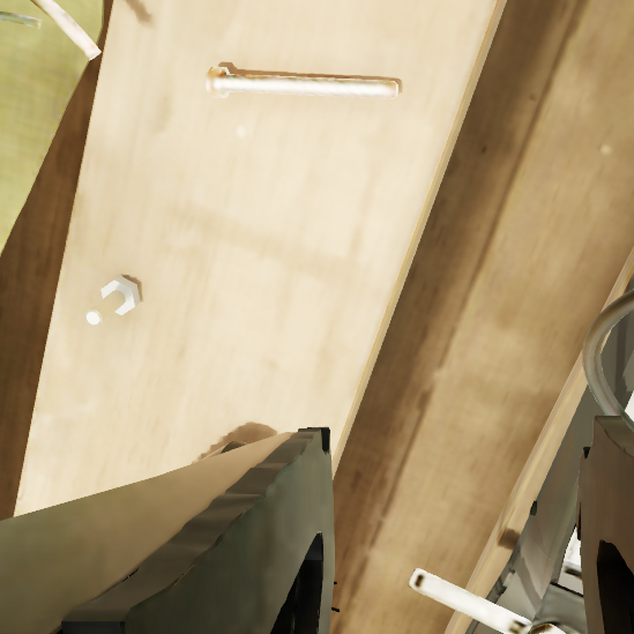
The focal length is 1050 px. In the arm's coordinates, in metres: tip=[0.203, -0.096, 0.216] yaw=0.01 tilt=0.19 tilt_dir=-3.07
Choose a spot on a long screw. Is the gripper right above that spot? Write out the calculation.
Long screw: at (374, 88)
Going straight down, the gripper lands at: (593, 43)
Gap right in the image ≈ -0.049 m
Gap up in the image ≈ 0.006 m, after correcting for the viewing angle (in raw pixels, the point is below the landing spot)
Image right, in the arm's axes = (cos(yaw), sin(yaw)) = (cos(0.01), sin(0.01)) = (1.000, 0.010)
Image up, in the arm's axes = (-sin(yaw), cos(yaw)) = (-0.010, 1.000)
Move = gap right × image right + gap up × image up = -0.049 × (1.000, 0.010) + 0.006 × (-0.010, 1.000) = (-0.049, 0.006) m
Target = tip + move = (0.203, -0.096) + (-0.049, 0.006) = (0.154, -0.090) m
Distance to move = √((-0.049)² + 0.006²) = 0.049 m
Lined up (within 0.02 m)? 0.049 ≥ 0.02, so no
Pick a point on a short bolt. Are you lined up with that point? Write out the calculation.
Short bolt: at (121, 301)
Going straight down, the gripper lands at: (593, 43)
Gap right in the image ≈ -0.124 m
Gap up in the image ≈ -0.057 m
Image right, in the arm's axes = (cos(yaw), sin(yaw)) = (cos(0.01), sin(0.01)) = (1.000, 0.010)
Image up, in the arm's axes = (-sin(yaw), cos(yaw)) = (-0.010, 1.000)
Move = gap right × image right + gap up × image up = -0.124 × (1.000, 0.010) + (-0.057) × (-0.010, 1.000) = (-0.123, -0.058) m
Target = tip + move = (0.203, -0.096) + (-0.123, -0.058) = (0.080, -0.154) m
Distance to move = √((-0.123)² + (-0.058)²) = 0.136 m
Lined up (within 0.02 m)? 0.136 ≥ 0.02, so no
